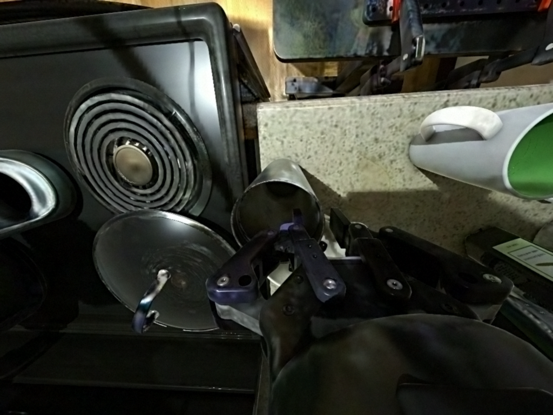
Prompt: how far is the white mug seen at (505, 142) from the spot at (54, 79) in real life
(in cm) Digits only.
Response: 53.8

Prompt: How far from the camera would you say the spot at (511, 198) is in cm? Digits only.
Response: 31.4

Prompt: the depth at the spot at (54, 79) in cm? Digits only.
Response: 24.7

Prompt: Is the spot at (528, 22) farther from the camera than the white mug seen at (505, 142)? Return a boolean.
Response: True

